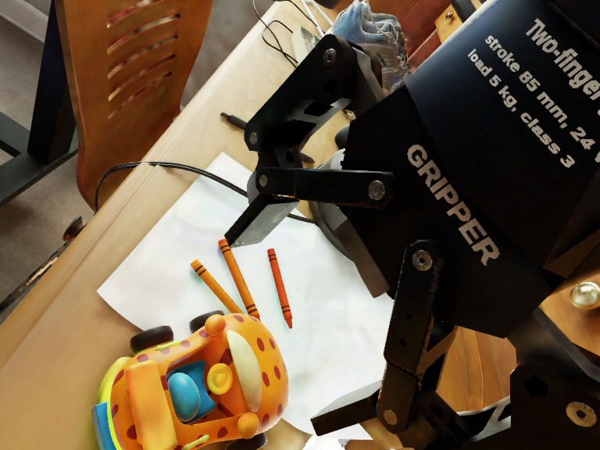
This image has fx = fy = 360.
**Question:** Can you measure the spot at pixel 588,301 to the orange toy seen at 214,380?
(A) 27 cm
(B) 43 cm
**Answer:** (A)

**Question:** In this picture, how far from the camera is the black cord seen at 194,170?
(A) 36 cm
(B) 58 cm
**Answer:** (A)

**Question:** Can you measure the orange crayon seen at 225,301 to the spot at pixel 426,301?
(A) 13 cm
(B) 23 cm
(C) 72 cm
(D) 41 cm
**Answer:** (B)

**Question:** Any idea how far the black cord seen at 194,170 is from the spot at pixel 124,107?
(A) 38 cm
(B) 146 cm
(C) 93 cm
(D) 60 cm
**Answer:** (A)

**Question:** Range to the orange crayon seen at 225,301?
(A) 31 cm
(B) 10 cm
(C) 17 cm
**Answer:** (A)

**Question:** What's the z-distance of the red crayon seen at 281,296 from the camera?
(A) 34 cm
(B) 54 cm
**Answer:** (A)

